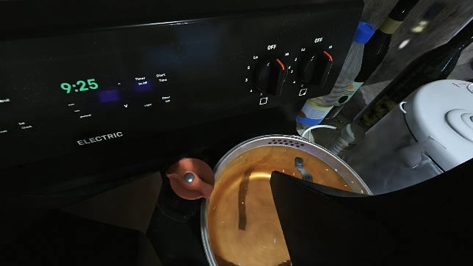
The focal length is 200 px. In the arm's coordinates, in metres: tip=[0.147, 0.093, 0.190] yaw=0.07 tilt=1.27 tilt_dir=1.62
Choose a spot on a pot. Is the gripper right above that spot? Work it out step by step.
Pot: pixel (194, 182)
Spot straight below the gripper: (210, 214)
Gap right in the image: about -0.021 m
Gap up in the image: about 0.031 m
Image right, in the arm's axes = (cos(yaw), sin(yaw)) = (cos(0.07), sin(0.07)) = (0.998, 0.070)
Image up, in the arm's axes = (-sin(yaw), cos(yaw)) = (-0.070, 0.998)
Move = gap right * image right + gap up * image up = -0.021 * (0.998, 0.070) + 0.031 * (-0.070, 0.998) = (-0.023, 0.029) m
New position = tip + move = (0.147, 0.093) + (-0.023, 0.029) = (0.124, 0.122) m
Length of the move = sqrt((-0.023)^2 + 0.029^2) = 0.037 m
Lined up (within 0.02 m)? 0.037 >= 0.02, so no
